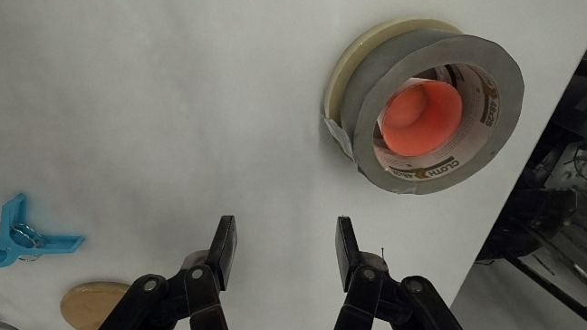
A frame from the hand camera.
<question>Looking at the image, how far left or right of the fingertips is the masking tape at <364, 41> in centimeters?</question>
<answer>Right: 5.4cm.</answer>
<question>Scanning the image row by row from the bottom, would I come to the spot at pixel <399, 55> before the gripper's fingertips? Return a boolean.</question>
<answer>False.</answer>
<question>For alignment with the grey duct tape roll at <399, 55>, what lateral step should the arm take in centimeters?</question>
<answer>Right: 6.4cm.</answer>
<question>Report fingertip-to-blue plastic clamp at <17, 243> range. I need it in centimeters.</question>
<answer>Approximately 33.8cm.</answer>
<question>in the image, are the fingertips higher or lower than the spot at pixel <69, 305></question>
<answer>Higher.</answer>
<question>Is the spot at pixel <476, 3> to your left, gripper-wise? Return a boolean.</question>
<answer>False</answer>
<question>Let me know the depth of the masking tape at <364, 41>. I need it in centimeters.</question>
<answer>Approximately 17.9cm.</answer>
